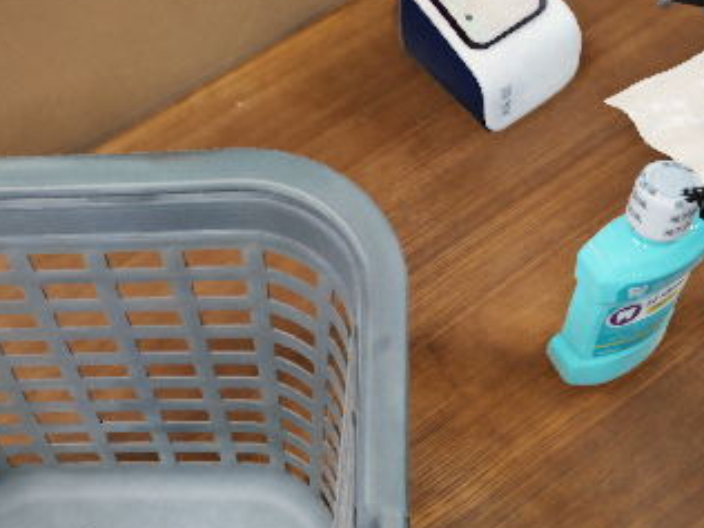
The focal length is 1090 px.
How far into the scene is the white barcode scanner at column 511, row 18, counting from the camera in inches?

31.5 inches.

what depth is the teal bottle at column 653, row 272 at
(in inches)

22.9 inches.

how far away is point column 219, row 431 from the camera in this shot
(in inches)

23.2 inches.

closest to cam between point column 76, row 275 and point column 582, row 411?

Point column 76, row 275.

From where the camera stands, is point column 79, row 497 or point column 74, row 70 closer?

Point column 79, row 497.

What is the distance between the white barcode scanner at column 511, row 18 and point column 38, row 67, measured point to point in inches?

13.2 inches.

If I'm looking through this camera, how far away is point column 38, row 67 in inches?

28.6 inches.

Let me check the distance from the teal bottle at column 653, row 272 to point column 76, row 275. (in inches)

11.6 inches.

